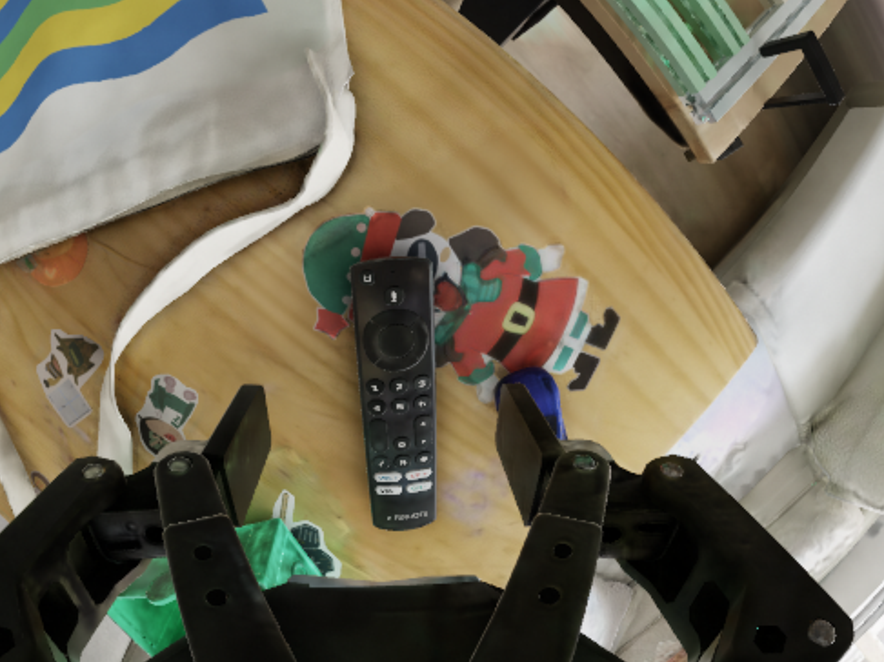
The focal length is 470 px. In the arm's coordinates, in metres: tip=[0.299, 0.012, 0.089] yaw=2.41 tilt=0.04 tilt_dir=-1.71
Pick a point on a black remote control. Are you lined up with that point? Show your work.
Black remote control: at (401, 490)
Where the gripper would land: (386, 326)
Gap right in the image: about 0.008 m
Gap up in the image: about -0.093 m
Image right, in the arm's axes = (cos(yaw), sin(yaw)) = (cos(2.41), sin(2.41)) = (-0.744, 0.668)
Image up, in the arm's axes = (-sin(yaw), cos(yaw)) = (-0.668, -0.744)
Move = gap right * image right + gap up * image up = 0.008 * (-0.744, 0.668) + (-0.093) * (-0.668, -0.744) = (0.056, 0.075) m
Target = tip + move = (0.299, 0.012) + (0.056, 0.075) = (0.355, 0.087) m
Length of the move = sqrt(0.056^2 + 0.075^2) = 0.094 m
Lined up (within 0.02 m)? 0.094 >= 0.02, so no
